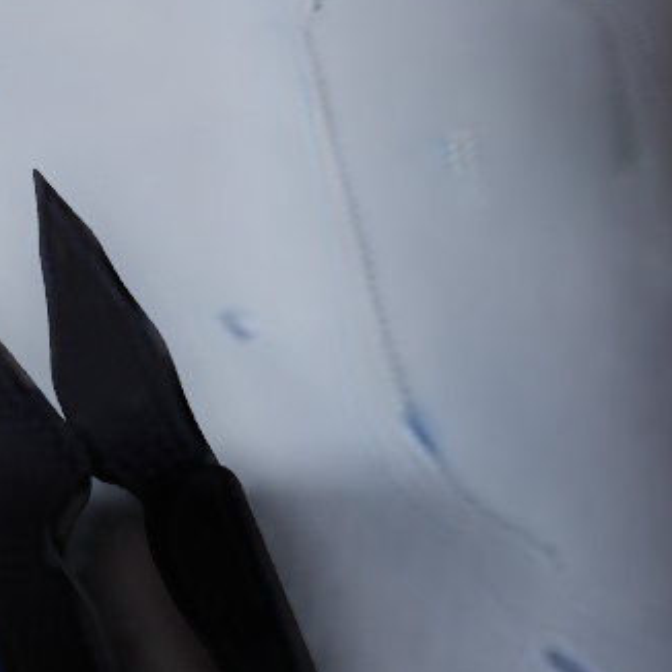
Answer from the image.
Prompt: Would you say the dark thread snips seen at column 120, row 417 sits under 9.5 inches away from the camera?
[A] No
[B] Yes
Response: [B]

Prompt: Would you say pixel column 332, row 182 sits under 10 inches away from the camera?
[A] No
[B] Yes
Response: [B]

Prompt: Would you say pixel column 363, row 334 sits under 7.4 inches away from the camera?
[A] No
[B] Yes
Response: [B]

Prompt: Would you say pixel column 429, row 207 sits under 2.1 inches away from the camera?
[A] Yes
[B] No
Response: [B]

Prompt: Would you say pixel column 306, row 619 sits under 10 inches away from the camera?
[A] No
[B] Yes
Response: [B]

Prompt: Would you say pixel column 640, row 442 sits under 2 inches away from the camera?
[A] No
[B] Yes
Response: [A]

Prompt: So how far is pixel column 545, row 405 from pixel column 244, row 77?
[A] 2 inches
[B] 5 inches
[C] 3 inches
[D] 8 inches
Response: [A]

